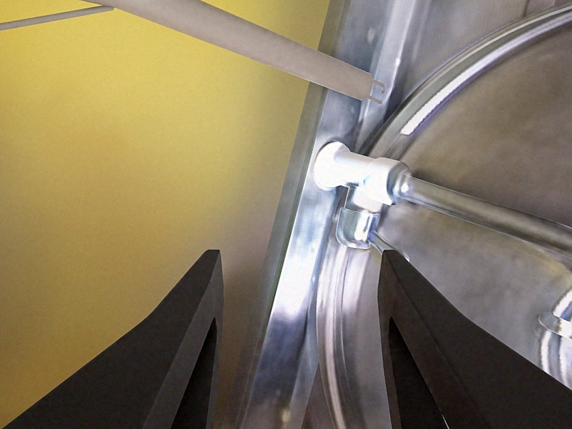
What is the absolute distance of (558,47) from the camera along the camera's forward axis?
40.8 centimetres

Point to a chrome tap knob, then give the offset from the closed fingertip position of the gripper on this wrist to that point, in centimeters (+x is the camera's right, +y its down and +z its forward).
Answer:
(360, 227), offset (5.5, -0.3, 32.9)

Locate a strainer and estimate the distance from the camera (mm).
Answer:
(217, 20), 372 mm

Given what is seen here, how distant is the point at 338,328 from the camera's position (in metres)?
0.51

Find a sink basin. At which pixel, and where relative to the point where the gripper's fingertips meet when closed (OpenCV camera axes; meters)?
[244,364], offset (-0.039, 0.115, 0.372)

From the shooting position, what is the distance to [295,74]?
1.407 ft

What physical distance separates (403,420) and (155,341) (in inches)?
2.06

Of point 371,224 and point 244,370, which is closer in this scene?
point 371,224

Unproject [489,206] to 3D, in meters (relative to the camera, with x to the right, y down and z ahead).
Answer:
(0.132, -0.005, 0.385)

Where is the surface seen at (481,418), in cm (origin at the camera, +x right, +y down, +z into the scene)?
(2.3, 2.4, 7.1)

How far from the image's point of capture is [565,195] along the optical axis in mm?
393

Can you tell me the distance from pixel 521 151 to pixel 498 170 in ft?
0.07

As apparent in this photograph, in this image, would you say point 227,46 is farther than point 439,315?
Yes

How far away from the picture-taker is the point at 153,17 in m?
0.35

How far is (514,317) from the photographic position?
40.5cm

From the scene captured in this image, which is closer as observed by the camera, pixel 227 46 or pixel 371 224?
pixel 227 46

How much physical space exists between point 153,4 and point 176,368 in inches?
11.86

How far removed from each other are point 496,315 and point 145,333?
0.37 m

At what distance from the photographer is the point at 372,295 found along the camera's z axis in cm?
47.8

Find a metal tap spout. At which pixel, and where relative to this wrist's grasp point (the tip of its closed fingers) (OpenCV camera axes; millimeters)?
(468, 208), offset (118, -17, 261)

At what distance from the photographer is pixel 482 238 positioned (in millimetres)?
424
